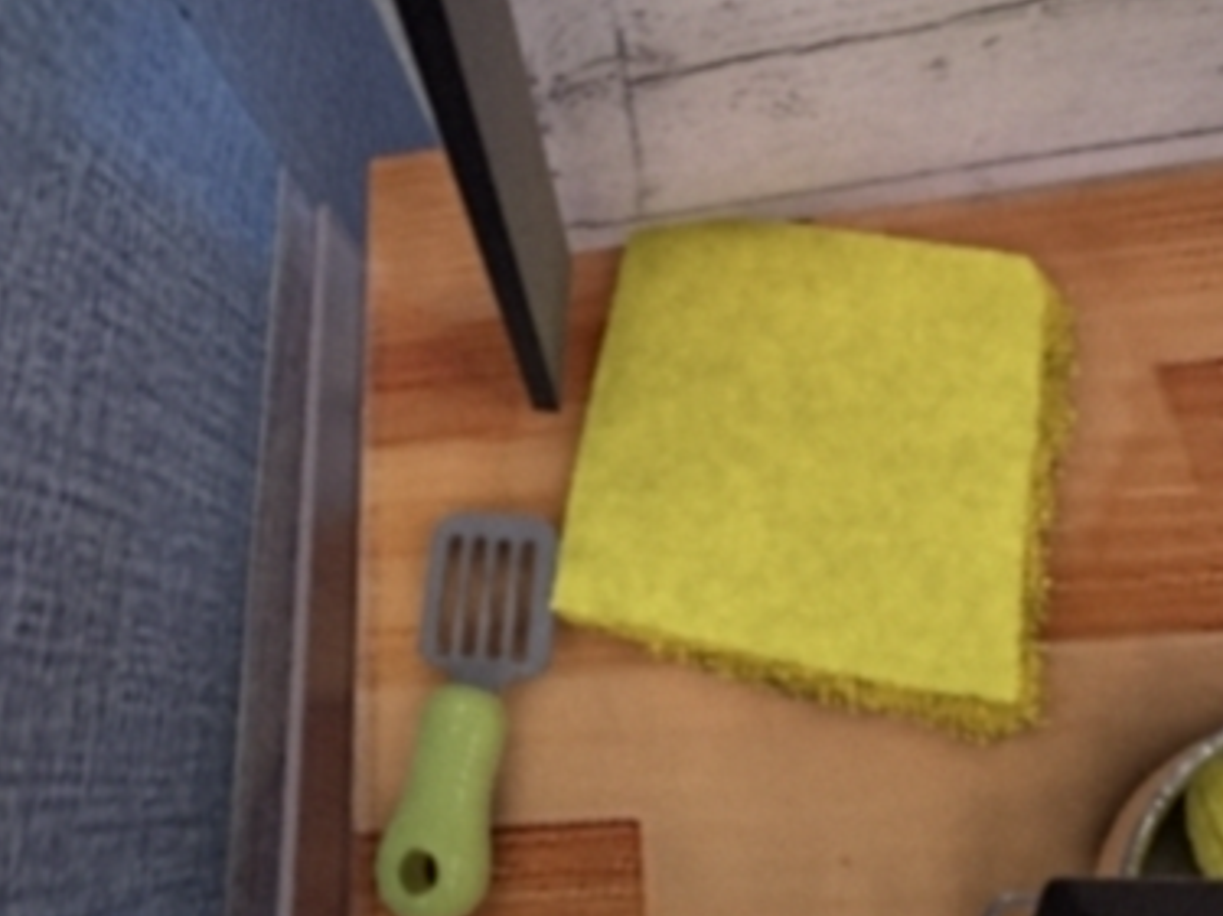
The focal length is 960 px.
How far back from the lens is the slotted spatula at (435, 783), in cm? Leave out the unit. 20.4
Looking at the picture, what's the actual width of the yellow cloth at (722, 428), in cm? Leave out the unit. 10.7
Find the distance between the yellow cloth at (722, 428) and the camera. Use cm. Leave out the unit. 23.0
